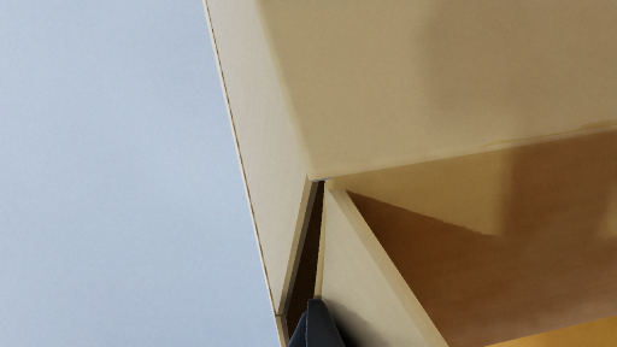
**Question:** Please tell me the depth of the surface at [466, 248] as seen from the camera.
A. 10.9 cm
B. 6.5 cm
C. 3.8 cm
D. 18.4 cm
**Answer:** A

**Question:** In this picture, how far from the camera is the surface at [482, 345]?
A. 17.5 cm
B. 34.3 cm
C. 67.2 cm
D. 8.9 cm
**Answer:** A

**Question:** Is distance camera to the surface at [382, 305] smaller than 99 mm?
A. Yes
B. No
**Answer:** A

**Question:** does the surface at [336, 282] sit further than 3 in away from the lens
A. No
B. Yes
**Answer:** B

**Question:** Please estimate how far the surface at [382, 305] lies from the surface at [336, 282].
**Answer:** 1.8 cm

